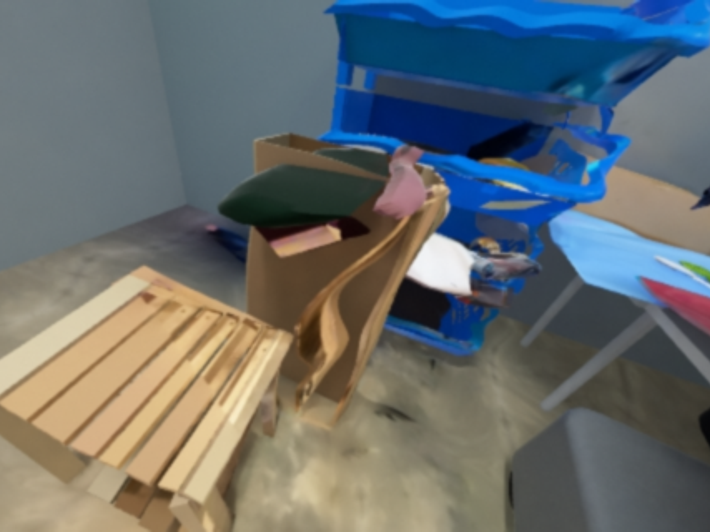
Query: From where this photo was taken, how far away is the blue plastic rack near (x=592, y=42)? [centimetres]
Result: From the look of it, the blue plastic rack near (x=592, y=42) is 42.4 cm from the camera.
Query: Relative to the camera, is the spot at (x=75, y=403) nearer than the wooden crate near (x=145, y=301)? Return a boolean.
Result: true
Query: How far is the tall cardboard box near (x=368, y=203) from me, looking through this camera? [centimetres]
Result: The camera sees the tall cardboard box near (x=368, y=203) at a depth of 39.6 cm.
